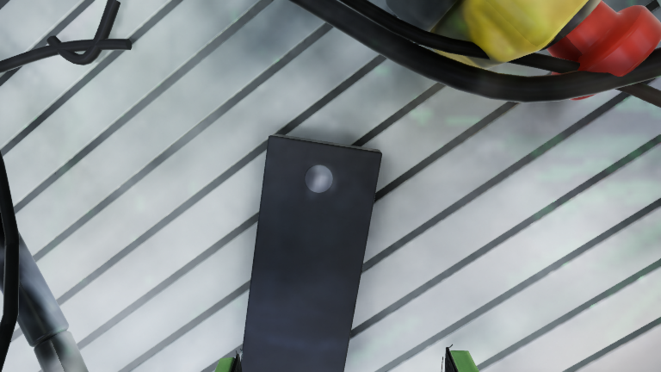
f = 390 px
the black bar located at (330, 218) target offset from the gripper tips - 0.3 inches to the left, 1.7 inches up, 2.2 inches forward
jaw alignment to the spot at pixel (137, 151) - 4.7 inches to the left, 2.8 inches up
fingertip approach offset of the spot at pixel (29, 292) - 0.5 inches
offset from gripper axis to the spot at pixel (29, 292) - 5.2 inches to the left, 0.9 inches up
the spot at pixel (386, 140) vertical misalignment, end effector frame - 3.1 inches up
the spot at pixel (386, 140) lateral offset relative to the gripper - 0.9 inches to the right
